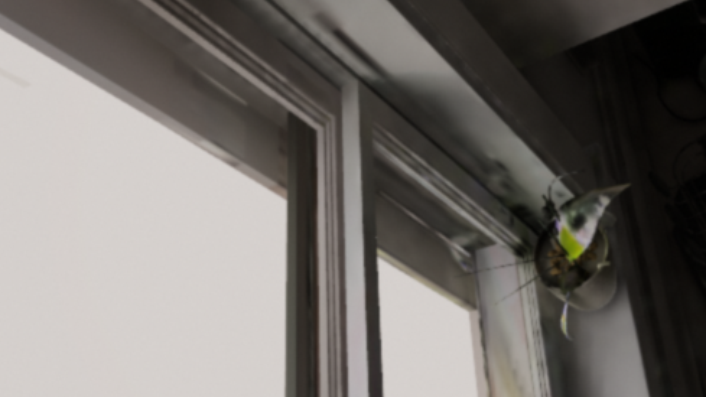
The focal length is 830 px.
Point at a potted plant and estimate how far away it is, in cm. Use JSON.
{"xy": [586, 275], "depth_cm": 100.3}
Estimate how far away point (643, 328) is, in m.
1.12
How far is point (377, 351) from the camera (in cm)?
68.8
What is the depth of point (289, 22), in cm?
72.4
